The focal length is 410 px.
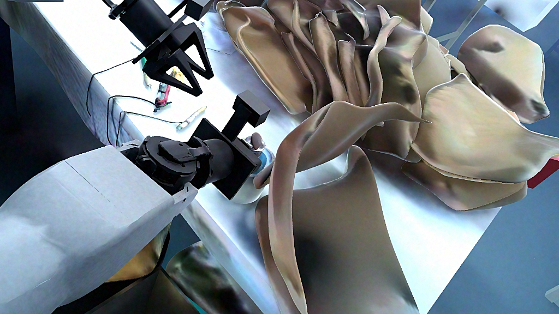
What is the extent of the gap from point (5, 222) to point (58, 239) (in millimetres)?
38

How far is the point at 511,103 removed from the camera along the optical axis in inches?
44.93

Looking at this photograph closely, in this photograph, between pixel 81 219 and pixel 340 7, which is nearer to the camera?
pixel 81 219

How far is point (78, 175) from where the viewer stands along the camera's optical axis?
13.96 inches

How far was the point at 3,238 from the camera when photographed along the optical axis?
288 millimetres

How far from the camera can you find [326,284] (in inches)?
24.42

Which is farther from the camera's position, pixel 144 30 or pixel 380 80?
pixel 380 80

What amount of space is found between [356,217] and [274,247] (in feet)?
0.627

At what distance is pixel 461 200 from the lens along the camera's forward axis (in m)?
0.946

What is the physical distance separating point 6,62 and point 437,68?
1329 millimetres

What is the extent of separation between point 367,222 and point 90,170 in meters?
0.472

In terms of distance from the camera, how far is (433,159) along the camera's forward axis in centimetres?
86.8

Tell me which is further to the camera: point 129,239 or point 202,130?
point 202,130

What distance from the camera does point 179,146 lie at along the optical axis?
1.501ft

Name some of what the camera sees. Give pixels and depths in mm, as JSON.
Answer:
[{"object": "brown curved sheet", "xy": [331, 229], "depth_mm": 684}]

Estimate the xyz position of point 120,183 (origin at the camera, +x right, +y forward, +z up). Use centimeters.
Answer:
(-14.5, 37.4, -2.4)

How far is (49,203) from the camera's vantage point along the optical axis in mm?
324

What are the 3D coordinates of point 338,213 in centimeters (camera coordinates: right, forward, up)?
(10.3, 71.6, -9.8)
